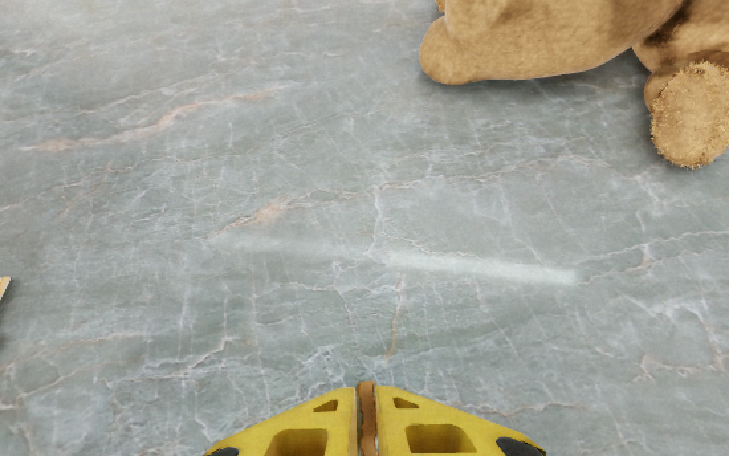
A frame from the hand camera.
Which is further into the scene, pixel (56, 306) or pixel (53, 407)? My answer is pixel (56, 306).
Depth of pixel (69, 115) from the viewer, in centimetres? Its depth is about 24.2 centimeters.
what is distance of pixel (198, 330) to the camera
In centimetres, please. Approximately 16.2 centimeters.
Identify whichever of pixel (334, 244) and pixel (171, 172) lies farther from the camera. Probably pixel (171, 172).
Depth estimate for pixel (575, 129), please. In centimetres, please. The camera is 21.5 centimeters from pixel (575, 129).
